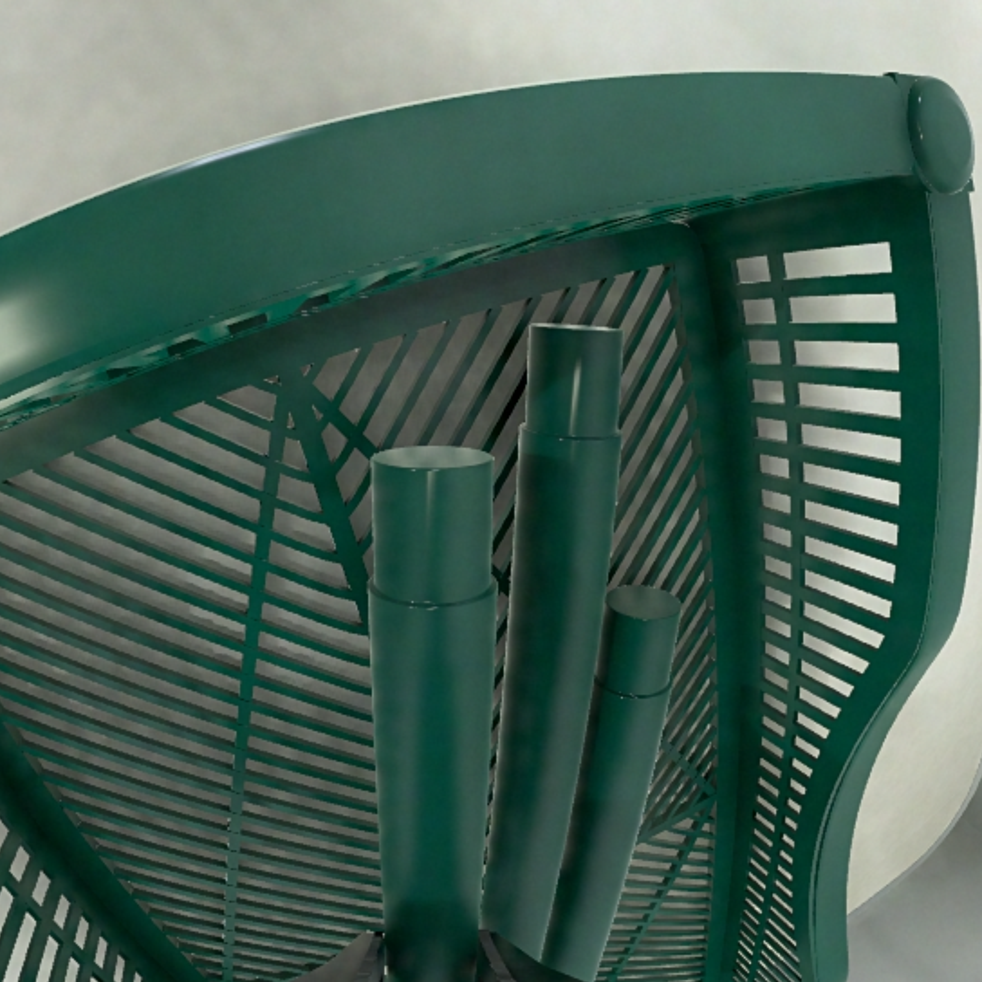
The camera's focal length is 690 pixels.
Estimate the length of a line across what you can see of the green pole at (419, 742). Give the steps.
True span ≈ 2.0 cm
Edges: (373, 742), (491, 742)
Span in pixels = 491 - 373 = 118 px
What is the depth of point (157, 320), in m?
0.062
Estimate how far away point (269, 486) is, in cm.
13.3
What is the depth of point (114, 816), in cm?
14.7
